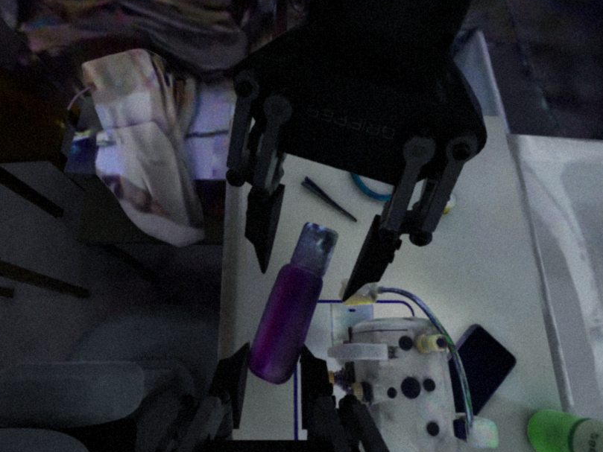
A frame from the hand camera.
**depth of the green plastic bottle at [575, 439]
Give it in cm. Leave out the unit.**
43.6

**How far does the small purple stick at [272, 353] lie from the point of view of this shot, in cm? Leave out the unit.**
19.9

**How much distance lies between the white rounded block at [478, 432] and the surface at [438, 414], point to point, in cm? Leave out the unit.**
3.1

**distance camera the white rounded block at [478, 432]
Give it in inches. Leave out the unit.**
11.6

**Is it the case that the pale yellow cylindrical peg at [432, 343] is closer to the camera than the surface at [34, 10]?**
Yep

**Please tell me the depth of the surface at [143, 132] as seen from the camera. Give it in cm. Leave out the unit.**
85.7

